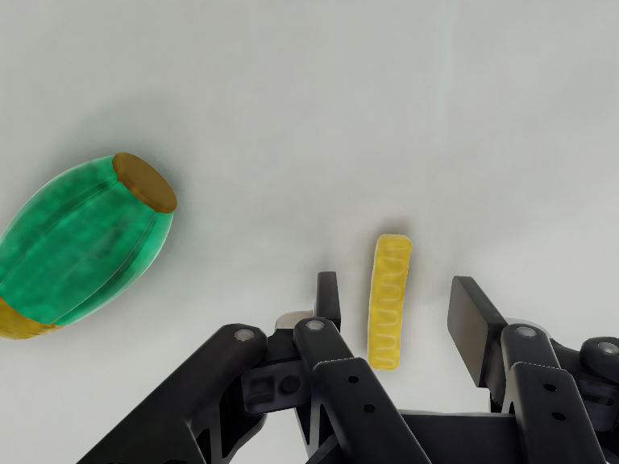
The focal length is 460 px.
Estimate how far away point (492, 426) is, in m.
0.092
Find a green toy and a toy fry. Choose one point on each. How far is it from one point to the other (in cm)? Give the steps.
Green toy: at (91, 205), depth: about 13.4 cm
Toy fry: at (393, 246), depth: about 16.4 cm
Difference across the image: about 9.4 cm
Depth difference = 16.4 - 13.4 = 3.0 cm
Total distance = sqrt(difference across the image^2 + depth difference^2) = sqrt(9.4^2 + 3.0^2) = 9.9 cm
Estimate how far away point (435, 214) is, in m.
0.172
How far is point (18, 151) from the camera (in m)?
0.169
